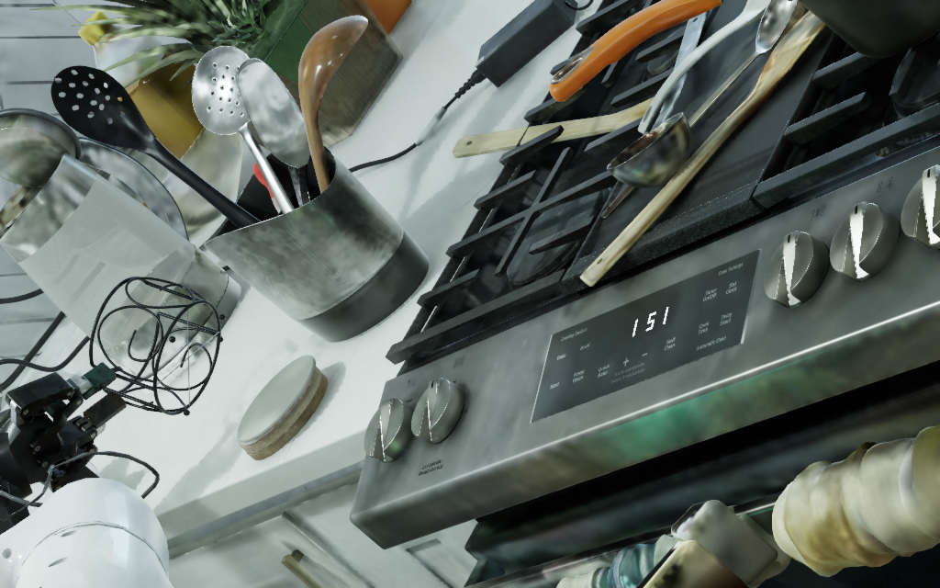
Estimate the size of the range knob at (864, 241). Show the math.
Actual size ~ 5.2 cm
Edge pixels: (845, 275), (884, 209)
Size in the image = sqrt((884 - 845)**2 + (275 - 209)**2) = 77 px
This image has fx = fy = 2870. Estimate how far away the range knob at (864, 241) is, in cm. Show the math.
Distance = focal length * actual size / size in the image = 2870 * 5.2 / 77 = 193.8 cm
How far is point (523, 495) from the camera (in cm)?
227.4
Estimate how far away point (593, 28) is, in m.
2.701
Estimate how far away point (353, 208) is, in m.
2.596
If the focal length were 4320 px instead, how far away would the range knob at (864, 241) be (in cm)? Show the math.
Distance = focal length * actual size / size in the image = 4320 * 5.2 / 77 = 291.7 cm
